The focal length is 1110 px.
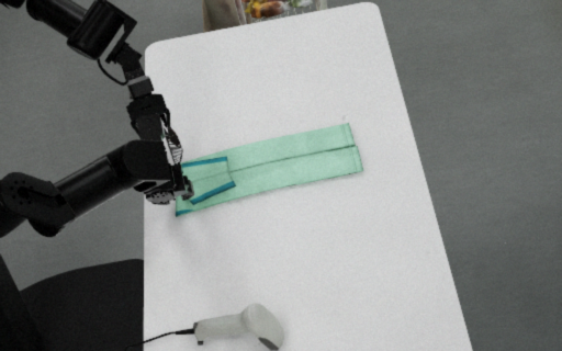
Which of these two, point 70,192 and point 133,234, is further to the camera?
point 133,234

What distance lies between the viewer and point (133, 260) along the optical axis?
9.682 feet

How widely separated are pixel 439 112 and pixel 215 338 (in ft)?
5.612

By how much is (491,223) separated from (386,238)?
1.080m

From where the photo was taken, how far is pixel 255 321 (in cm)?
200.3

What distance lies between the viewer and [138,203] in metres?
3.516

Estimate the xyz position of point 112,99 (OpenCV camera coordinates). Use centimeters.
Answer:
(-59.6, -27.0, 393.2)

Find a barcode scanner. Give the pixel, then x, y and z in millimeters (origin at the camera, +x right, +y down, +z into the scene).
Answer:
(260, 324), at (-37, 269, 2008)

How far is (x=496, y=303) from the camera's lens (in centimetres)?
299.3

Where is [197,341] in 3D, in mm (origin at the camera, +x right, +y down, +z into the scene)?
(-158, 313, 2090)

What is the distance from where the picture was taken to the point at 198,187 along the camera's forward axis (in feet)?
7.823

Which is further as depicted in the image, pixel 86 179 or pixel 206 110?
pixel 206 110

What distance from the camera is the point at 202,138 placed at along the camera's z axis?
252.1cm

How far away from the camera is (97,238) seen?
3431 mm

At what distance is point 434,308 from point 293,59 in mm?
856

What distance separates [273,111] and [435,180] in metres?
0.967

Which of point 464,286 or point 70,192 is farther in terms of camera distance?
point 464,286

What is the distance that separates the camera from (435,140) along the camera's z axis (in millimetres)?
3498
